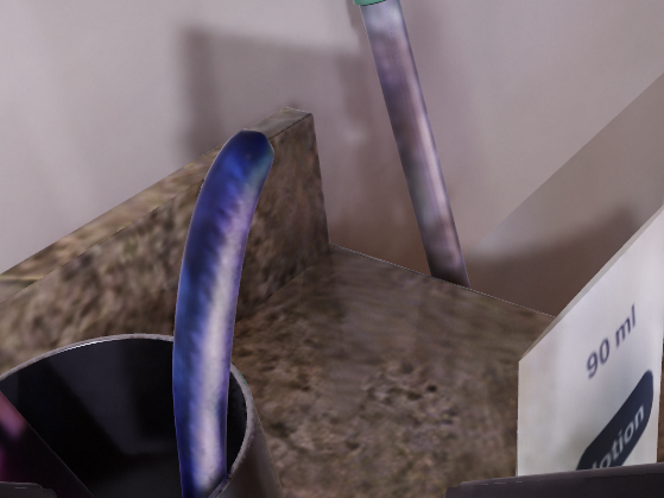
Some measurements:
Q: How much is the distance from the white lotion tube @ (583, 399) to the spot at (97, 433)?
A: 0.15 m.
Q: What's the camera depth reading for the dark blue toothbrush @ (197, 302)?
A: 0.17 m.
Q: Depth of the white lotion tube @ (583, 399) from the viewer?
A: 0.16 m.
Q: Check whether the distance from the camera to the spot at (337, 432) exceeds 0.25 m. True or false?
A: True.
Q: Give me the depth of the spot at (269, 117).
A: 0.44 m.
Q: I need to know: is the spot at (97, 433) nearer the camera than the spot at (308, 427) is? True or false?
A: True.
Q: Estimate the real-world distance between the dark blue toothbrush @ (197, 302) and the spot at (377, 328).
A: 0.25 m.
